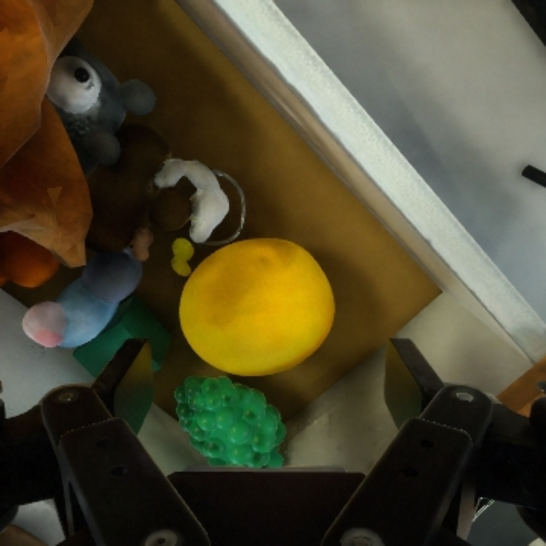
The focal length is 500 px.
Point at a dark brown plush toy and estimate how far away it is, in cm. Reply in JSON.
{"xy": [117, 222], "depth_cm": 19.3}
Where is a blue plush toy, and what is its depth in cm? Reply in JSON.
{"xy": [61, 317], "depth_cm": 19.9}
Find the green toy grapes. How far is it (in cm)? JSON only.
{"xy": [219, 436], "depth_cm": 23.3}
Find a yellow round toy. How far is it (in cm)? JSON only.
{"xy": [270, 311], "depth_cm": 18.9}
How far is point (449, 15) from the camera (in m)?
0.665
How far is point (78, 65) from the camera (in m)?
0.172
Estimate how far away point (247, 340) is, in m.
0.192
